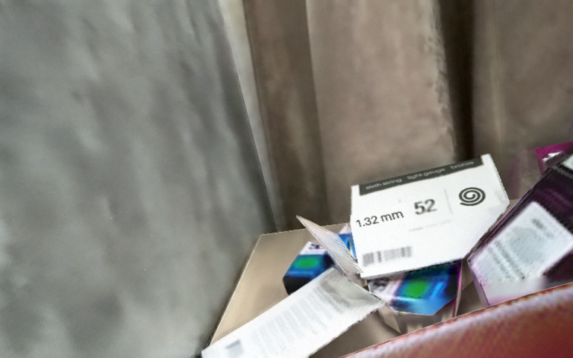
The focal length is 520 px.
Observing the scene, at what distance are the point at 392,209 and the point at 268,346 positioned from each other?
0.428 feet

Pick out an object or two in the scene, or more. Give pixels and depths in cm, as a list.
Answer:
- white packet [384, 223]: 34.7 cm

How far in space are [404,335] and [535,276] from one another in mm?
172

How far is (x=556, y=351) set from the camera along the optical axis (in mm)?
73

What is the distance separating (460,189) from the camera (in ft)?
1.139

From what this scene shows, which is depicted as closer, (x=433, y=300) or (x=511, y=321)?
(x=511, y=321)

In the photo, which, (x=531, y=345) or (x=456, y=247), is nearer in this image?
(x=531, y=345)

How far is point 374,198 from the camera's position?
0.375 metres

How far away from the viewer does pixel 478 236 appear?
0.997 ft

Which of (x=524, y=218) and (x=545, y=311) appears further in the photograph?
(x=524, y=218)

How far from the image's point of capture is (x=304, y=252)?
366 millimetres

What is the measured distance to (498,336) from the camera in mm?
78

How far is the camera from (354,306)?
0.274 metres

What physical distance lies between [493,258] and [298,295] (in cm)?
11.6

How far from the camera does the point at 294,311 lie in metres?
0.304

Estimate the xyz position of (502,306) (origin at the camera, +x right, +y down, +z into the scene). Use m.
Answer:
(0.035, 0.021, 0.083)

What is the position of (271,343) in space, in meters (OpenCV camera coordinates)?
(-0.008, 0.091, 0.287)

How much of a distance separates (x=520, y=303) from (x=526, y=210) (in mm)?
205
